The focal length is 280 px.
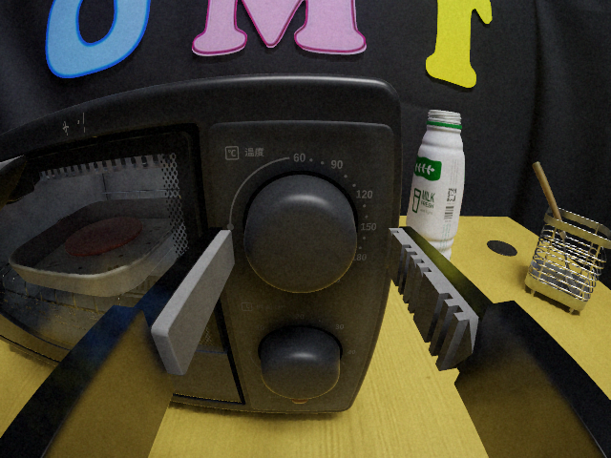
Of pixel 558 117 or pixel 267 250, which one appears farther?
pixel 558 117

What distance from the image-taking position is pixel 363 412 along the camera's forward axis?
0.529 feet

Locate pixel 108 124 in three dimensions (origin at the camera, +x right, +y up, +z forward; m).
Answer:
(-0.070, 0.037, 0.077)

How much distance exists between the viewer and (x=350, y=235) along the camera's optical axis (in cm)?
7.7

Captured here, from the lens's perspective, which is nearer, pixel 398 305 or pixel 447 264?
pixel 447 264

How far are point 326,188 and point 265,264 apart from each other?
0.093 ft

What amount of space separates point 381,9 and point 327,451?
0.718 m

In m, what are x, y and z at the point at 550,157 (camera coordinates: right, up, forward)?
(0.781, 0.227, 0.623)

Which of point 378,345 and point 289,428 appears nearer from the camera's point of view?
point 289,428

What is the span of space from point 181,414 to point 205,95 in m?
0.196

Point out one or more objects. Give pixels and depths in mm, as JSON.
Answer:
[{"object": "silver wire basket", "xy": [541, 285], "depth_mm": 251}, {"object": "wooden-handled spoon", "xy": [543, 182], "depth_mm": 267}, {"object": "white drink bottle", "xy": [446, 146], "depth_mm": 247}]

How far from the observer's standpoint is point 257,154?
0.083 meters

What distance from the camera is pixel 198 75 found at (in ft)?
1.601

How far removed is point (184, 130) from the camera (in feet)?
0.286

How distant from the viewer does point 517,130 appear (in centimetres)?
63.9

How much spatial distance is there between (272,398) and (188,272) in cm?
12.1

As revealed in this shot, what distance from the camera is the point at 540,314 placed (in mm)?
230

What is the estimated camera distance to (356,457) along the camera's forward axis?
129 mm
